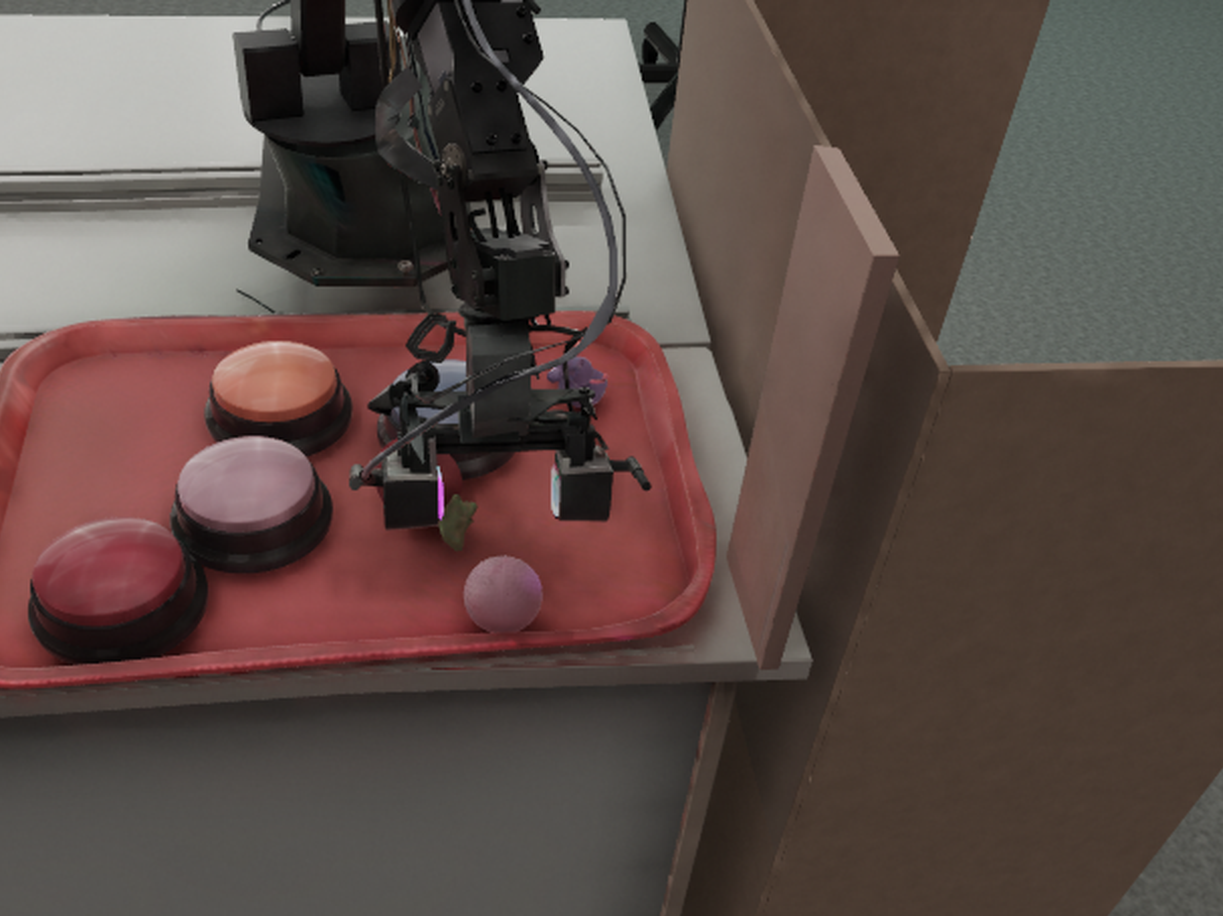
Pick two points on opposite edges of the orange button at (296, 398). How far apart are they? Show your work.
True size ≈ 8.5 cm
Endpoints: (210, 386), (352, 406)
Apparent size = √((352 - 210)² + (406 - 386)²) = 143 px
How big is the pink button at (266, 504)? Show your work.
True size ≈ 8.7 cm
Endpoints: (171, 504), (332, 504)
Apparent size = 332 - 171 = 161 px
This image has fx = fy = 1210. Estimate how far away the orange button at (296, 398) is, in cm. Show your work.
Distance = focal length × true size / apparent size = 1210 × 8.5 / 143 = 71.9 cm
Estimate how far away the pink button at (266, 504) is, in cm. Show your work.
Distance = focal length × true size / apparent size = 1210 × 8.7 / 161 = 65.4 cm
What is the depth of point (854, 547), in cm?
63.5
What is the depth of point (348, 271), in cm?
80.8
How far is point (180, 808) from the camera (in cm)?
72.1
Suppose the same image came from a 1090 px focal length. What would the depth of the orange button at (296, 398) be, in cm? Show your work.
Distance = focal length × true size / apparent size = 1090 × 8.5 / 143 = 64.8 cm
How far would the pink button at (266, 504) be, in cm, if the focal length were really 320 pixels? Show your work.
Distance = focal length × true size / apparent size = 320 × 8.7 / 161 = 17.3 cm
